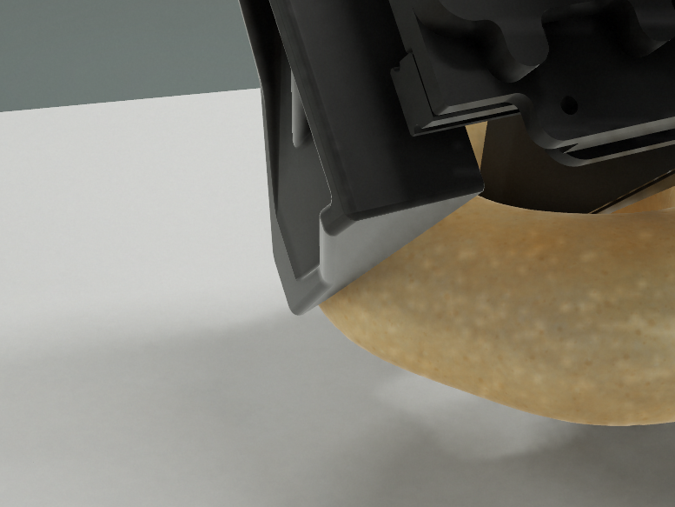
The estimated depth of the spot at 600,76 from the camera is eight inches.
The spot at 409,218 lies at roughly eight inches from the camera.
When the spot at 416,381 and the spot at 391,214 are compared by distance to the camera, the closer is the spot at 391,214.
As the crow flies, the spot at 148,345 to the spot at 391,214 is six inches.
